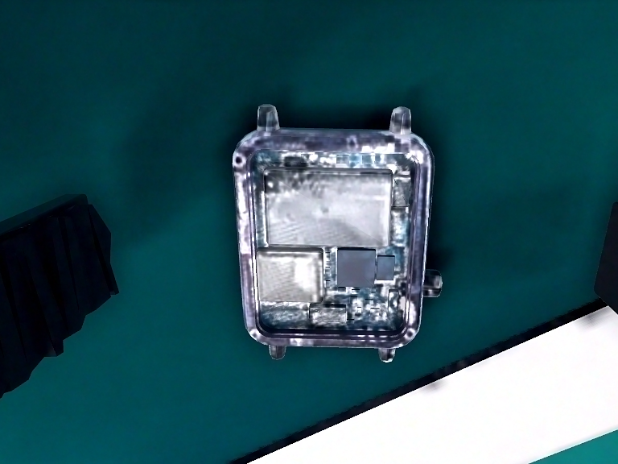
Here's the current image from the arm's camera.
Q: Depth ordering question: the spot at <393, 19> in front of the spot at <318, 384> relative to the camera?
A: yep
Q: Depth ordering question: the spot at <18, 245> in front of the spot at <87, 169> relative to the camera?
A: yep
Q: how far between the spot at <87, 169> and the spot at <393, 19>
A: approximately 7.1 centimeters
Q: Please report the distance between the lens and the spot at <256, 362>.
A: approximately 11.3 centimeters
Q: Could you estimate how far the spot at <518, 267> is from the camera?
A: approximately 9.7 centimeters
Q: How long would a straight line from the spot at <518, 267> to the spot at <18, 245> be?
A: approximately 9.5 centimeters
Q: How far does the spot at <368, 287> sit from the spot at <318, 384>?
A: approximately 3.5 centimeters
Q: What distance separates the spot at <368, 287> from the camera?
A: approximately 9.5 centimeters
